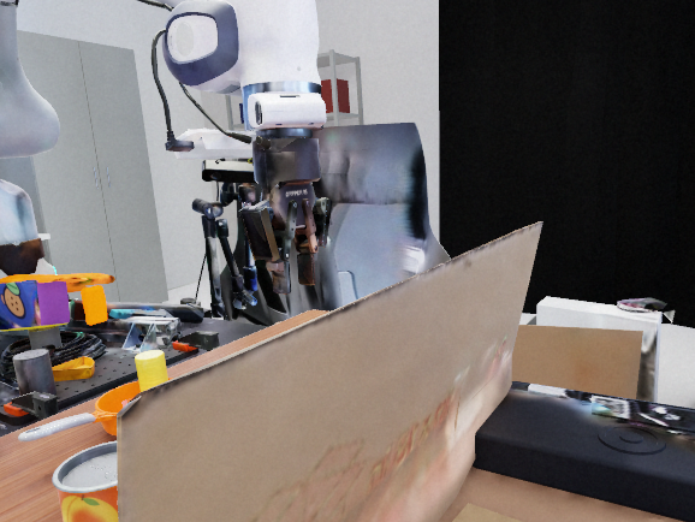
what is distance of the spot at pixel <629, 505> to the camera
Give it in cm. From where the picture was taken, the spot at pixel <629, 505> is about 56.5 cm away.
which one closer to camera, the long black box @ <649, 448> or the fruit can @ <101, 462>? Of the long black box @ <649, 448> and the fruit can @ <101, 462>, the camera is closer to the fruit can.
Estimate how far from the lens the spot at pixel <615, 475> is. Give it in cm. The spot at pixel <615, 475> is at a depth of 56.7 cm.
distance from camera to the spot at pixel <168, 334>? Give it in cm. The range from the camera to the spot at pixel <168, 334> is 94.4 cm.
How far is it from the long black box @ <649, 448> over to the fruit can @ <101, 462>? Give it in cm. The 3D distance between the long black box @ <649, 448> and the fruit can @ <101, 462> comes to 54.0 cm.
checking depth order, the spot at pixel <214, 505> or the spot at pixel <514, 239> nearer the camera? Of the two, the spot at pixel <214, 505> and the spot at pixel <514, 239>, the one nearest the camera is the spot at pixel <214, 505>.
